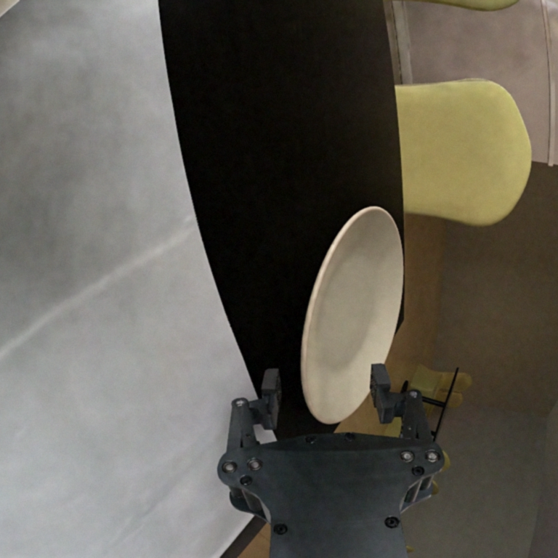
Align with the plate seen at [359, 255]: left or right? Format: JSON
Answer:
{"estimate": "right"}
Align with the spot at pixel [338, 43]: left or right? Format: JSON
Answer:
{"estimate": "right"}
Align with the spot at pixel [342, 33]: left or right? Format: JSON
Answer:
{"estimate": "right"}
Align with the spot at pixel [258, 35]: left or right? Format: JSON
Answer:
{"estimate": "left"}
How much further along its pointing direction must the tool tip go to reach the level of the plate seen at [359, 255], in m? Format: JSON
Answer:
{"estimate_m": 0.099}
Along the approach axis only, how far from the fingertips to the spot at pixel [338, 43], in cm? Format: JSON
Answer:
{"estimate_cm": 9.6}
